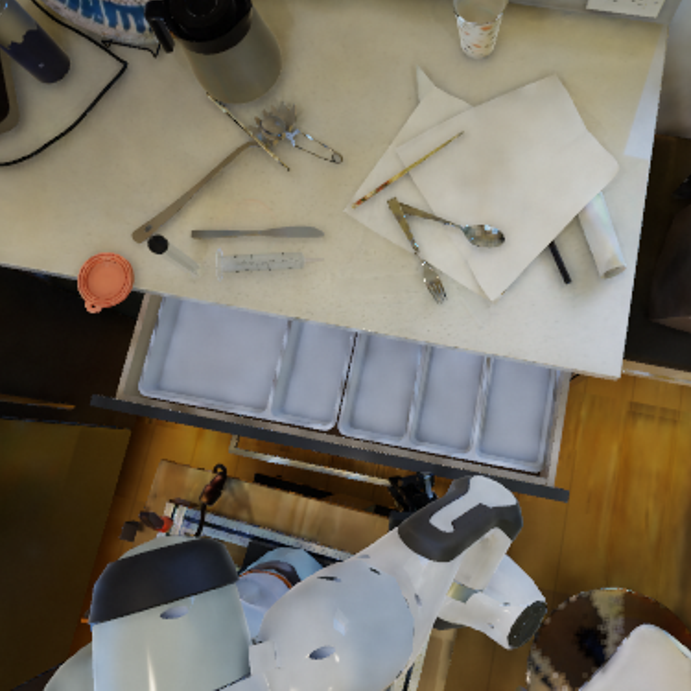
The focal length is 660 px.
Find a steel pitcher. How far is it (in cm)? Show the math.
Pixel: (253, 72)
Endpoints: (186, 57), (257, 12)
Span in the image = √((257 - 186)² + (57 - 12)²) = 84 px
Physical span ≈ 13.5 cm
Distance = focal length × physical span / span in the image = 660 × 13.5 / 84 = 106.1 cm
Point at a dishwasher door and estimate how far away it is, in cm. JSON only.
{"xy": [6, 505], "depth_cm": 135.8}
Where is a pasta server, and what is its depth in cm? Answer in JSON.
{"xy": [163, 220], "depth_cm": 111.6}
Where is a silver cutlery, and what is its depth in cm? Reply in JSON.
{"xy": [492, 240], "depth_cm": 107.1}
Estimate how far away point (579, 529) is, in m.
1.853
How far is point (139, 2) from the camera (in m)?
1.145
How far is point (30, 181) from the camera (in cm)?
115.1
